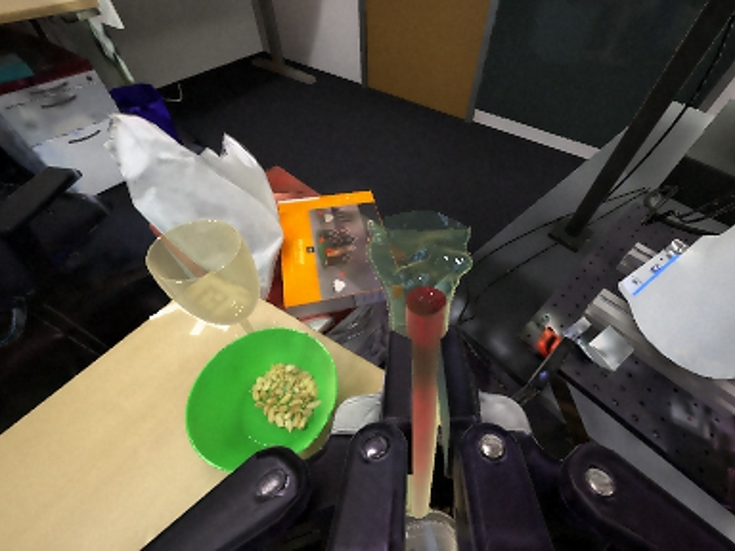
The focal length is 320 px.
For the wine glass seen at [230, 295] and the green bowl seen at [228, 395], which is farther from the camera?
green bowl
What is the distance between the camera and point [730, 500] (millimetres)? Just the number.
288
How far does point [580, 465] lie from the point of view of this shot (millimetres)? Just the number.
53
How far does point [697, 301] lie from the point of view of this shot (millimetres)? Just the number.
298
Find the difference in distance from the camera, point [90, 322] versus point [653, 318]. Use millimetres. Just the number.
1064
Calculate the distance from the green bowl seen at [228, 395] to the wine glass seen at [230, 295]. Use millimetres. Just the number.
161
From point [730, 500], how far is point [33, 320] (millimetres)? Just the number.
1781
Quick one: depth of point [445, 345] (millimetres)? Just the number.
90
